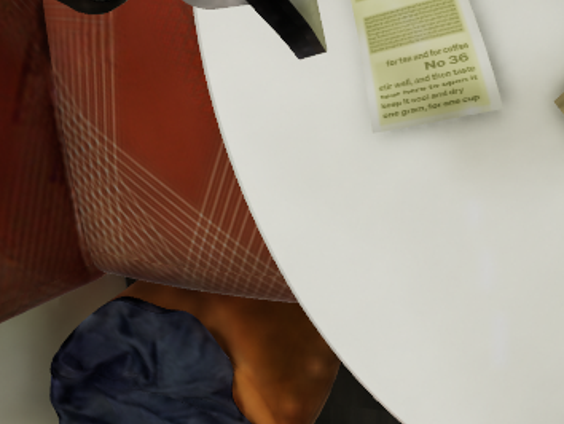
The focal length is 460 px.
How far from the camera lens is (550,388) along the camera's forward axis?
189mm

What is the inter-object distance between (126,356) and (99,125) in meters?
0.349

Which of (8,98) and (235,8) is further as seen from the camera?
(8,98)

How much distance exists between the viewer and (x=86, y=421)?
27.60 inches

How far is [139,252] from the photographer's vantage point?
0.632 meters

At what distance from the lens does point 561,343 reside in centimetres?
18.2

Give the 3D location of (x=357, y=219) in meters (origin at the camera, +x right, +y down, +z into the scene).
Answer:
(0.033, 0.003, 0.200)

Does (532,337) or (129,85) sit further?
(129,85)

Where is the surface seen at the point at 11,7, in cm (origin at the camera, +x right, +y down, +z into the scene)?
(-37.1, -27.9, 51.2)

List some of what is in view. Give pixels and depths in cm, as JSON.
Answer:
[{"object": "yellow packet", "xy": [429, 83], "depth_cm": 16.7}, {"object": "dark blue cloth", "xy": [147, 372], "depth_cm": 64.0}]

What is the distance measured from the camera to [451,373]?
0.206 metres

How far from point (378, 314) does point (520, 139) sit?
0.328 ft

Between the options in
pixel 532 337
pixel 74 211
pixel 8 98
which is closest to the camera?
pixel 532 337

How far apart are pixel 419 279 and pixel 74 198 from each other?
1.933ft

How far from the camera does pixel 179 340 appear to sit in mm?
611

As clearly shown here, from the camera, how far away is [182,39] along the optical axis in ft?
1.620

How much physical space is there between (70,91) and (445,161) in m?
0.569

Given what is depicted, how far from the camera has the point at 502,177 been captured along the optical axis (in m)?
0.172
